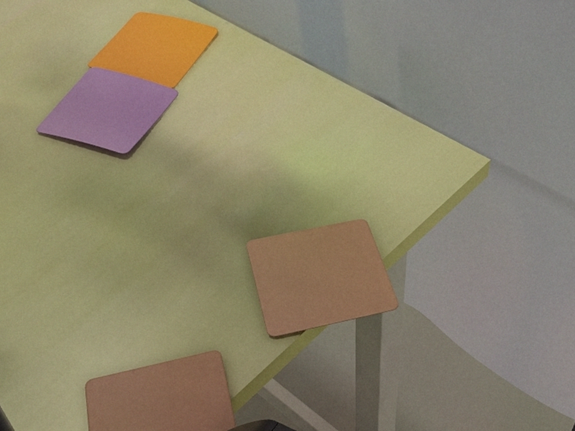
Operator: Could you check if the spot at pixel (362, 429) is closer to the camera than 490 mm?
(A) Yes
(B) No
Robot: B
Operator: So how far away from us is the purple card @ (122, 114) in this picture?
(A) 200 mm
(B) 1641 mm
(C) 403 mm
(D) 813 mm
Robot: D
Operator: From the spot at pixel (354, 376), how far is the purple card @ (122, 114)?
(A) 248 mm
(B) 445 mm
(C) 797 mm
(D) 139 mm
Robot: C
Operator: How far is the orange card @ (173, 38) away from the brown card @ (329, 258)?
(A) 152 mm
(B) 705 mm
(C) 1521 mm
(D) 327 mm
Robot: D
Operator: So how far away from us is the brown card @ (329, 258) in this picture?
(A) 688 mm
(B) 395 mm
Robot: A
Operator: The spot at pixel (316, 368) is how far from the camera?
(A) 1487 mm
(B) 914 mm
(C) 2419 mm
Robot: A
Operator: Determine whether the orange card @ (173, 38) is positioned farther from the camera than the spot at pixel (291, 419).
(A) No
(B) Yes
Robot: A
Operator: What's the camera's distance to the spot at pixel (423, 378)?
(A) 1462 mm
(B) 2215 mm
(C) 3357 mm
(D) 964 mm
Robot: A
